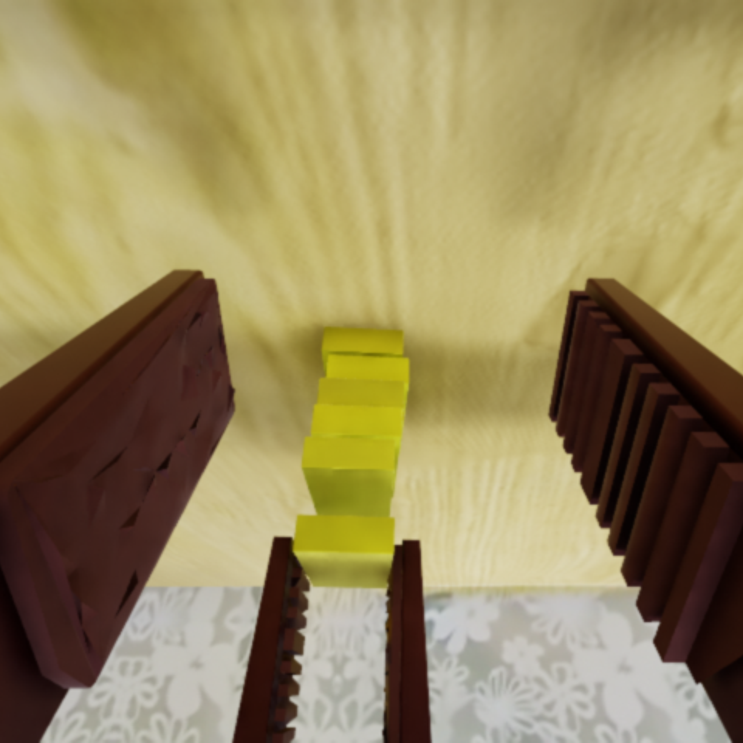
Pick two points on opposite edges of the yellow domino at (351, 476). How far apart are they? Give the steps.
True size ~ 2.0 cm
Endpoints: (305, 475), (392, 478)
Apparent size = sqrt((392 - 305)**2 + (478 - 475)**2) = 87 px
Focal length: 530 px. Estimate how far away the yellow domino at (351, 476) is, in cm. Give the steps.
Distance = focal length * true size / apparent size = 530 * 2.0 / 87 = 12.2 cm
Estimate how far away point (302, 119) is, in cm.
8.6
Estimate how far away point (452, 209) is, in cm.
10.2
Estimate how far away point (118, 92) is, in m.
0.082
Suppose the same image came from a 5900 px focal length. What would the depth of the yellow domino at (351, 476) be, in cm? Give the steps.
Distance = focal length * true size / apparent size = 5900 * 2.0 / 87 = 135.6 cm
